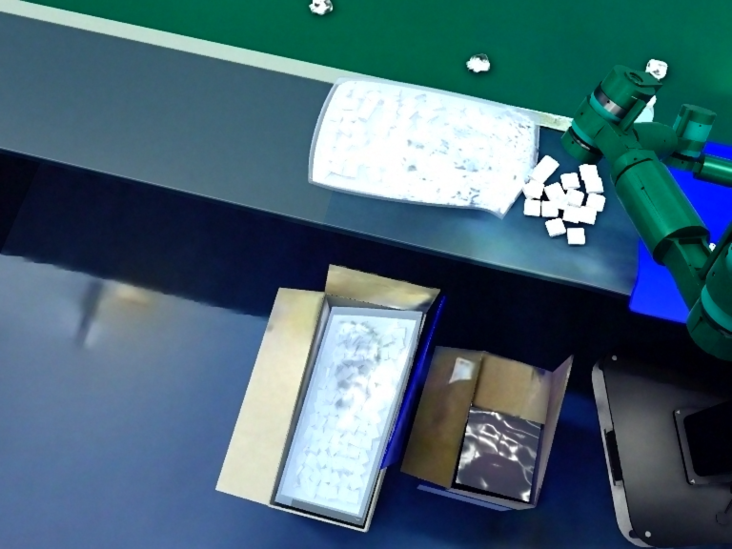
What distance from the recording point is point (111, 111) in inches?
65.51

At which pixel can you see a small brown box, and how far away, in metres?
(460, 416), 1.761 metres

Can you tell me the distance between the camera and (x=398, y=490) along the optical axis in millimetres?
2106

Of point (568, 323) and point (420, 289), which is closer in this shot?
point (420, 289)

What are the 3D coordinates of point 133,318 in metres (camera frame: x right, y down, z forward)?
(-0.712, 0.136, 2.282)

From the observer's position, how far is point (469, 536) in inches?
81.23

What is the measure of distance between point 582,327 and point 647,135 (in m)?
1.265

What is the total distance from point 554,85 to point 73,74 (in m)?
1.089

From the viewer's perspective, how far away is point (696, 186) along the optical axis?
62.05 inches

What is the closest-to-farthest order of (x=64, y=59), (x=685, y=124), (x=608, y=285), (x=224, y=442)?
(x=685, y=124)
(x=608, y=285)
(x=64, y=59)
(x=224, y=442)

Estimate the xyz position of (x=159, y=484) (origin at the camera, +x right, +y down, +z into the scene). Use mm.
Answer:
(-588, 599, 2120)

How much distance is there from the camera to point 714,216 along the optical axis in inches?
61.24

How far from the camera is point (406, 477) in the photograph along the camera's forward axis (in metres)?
2.117

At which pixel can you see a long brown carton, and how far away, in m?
(326, 401), 1.770 m

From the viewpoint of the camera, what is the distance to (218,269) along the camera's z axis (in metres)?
2.330

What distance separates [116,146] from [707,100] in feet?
4.295

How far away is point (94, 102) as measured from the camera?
5.485ft

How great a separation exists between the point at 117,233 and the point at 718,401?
70.63 inches

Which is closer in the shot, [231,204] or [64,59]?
[231,204]
